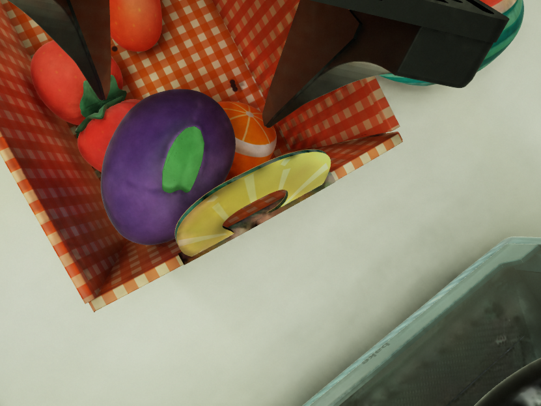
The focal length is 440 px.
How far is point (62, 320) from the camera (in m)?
0.287
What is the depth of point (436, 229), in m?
0.341
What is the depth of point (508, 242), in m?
0.306
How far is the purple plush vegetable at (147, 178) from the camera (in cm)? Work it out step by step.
Real span ≈ 7.8 cm
Endpoints: (110, 221), (216, 101)
Span in pixels = √((216 − 110)² + (221 − 101)²) = 160 px
Depth = focal length × real span / span in pixels = 440 × 7.8 / 160 = 21.4 cm
